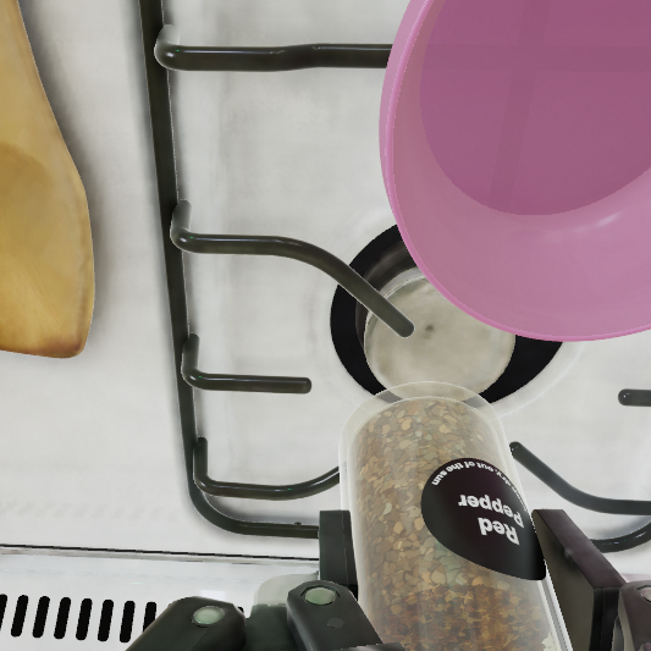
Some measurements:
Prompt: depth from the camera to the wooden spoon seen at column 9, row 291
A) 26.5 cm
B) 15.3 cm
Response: A

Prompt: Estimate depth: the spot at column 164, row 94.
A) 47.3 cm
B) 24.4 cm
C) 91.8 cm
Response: B

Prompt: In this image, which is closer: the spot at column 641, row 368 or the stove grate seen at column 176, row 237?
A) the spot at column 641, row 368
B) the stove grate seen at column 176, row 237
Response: B

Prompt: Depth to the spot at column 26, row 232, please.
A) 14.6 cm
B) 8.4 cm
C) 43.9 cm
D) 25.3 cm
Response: D

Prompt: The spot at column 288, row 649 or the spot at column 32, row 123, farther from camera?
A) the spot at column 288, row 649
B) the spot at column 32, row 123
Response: B

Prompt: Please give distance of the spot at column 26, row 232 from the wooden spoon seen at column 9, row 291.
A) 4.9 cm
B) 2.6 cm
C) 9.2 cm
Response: B

